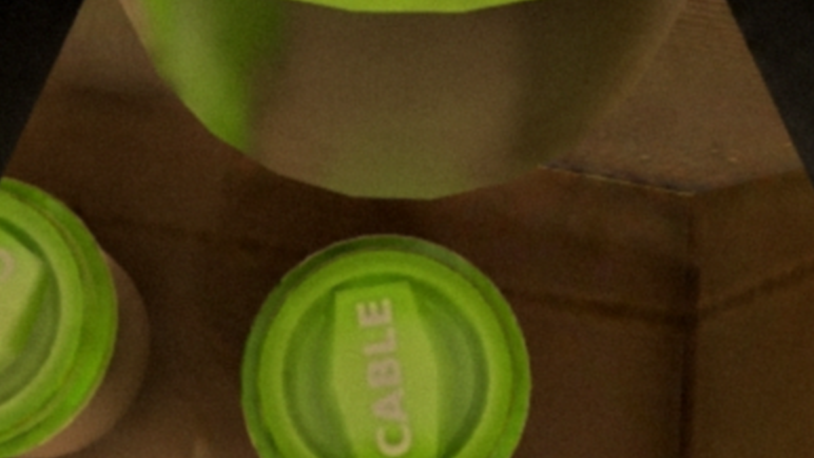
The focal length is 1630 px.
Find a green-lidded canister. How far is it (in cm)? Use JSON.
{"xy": [418, 406], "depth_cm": 28.1}
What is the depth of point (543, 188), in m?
0.36
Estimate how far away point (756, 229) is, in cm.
32.8
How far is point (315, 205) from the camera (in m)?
0.36
